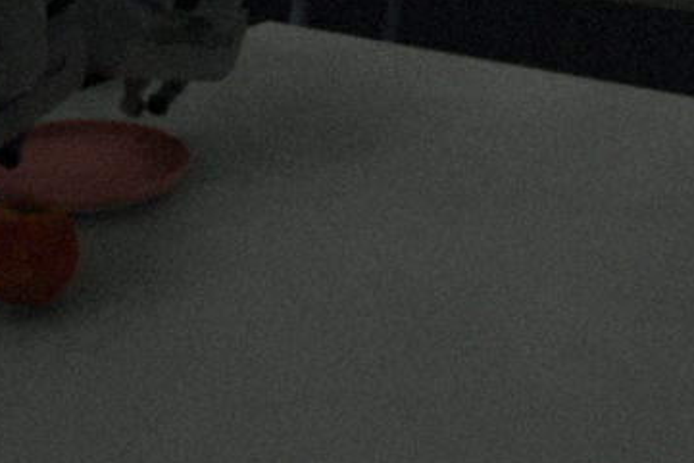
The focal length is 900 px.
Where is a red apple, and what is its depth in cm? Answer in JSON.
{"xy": [29, 235], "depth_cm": 58.8}
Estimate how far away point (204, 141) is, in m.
0.93
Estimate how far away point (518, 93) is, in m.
1.12
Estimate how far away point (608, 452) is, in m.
0.51
